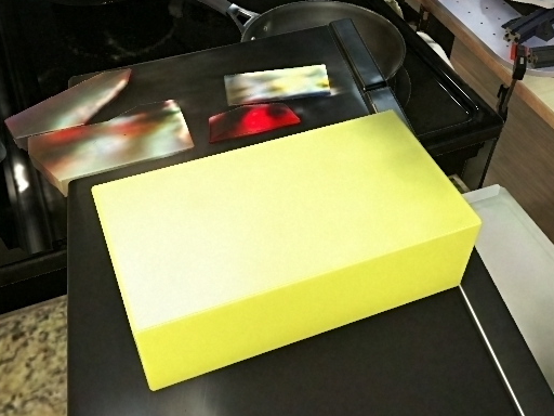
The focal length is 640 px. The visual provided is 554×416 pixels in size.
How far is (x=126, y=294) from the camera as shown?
0.926ft

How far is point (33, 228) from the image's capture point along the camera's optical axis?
0.674 metres

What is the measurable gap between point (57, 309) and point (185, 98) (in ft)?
1.092

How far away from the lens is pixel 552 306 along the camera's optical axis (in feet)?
2.221

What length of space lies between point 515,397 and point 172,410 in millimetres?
164

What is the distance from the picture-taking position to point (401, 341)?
0.328 m

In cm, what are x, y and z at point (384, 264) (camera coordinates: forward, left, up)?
(30.5, -5.1, -2.7)

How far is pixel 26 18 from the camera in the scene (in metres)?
0.965

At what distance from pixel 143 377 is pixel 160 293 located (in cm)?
5.8

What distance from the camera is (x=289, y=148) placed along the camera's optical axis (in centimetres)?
34.5

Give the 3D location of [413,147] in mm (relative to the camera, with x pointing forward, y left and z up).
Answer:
(346, -74, 32)

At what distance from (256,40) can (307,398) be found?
12.02 inches

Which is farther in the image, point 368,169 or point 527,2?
point 527,2

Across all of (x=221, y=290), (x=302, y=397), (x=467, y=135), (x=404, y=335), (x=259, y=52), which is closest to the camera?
(x=221, y=290)

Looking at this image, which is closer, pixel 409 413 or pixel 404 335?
pixel 409 413

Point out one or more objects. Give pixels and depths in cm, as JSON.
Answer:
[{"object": "flat angular slab", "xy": [37, 119], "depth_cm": 44.1}, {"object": "white rectangular block", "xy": [288, 83], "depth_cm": 46.8}, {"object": "flat mottled slab", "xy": [168, 132], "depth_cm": 43.1}, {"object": "yellow block", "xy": [222, 258], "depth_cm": 29.5}]

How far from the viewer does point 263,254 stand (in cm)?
29.7

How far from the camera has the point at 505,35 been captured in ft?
3.774
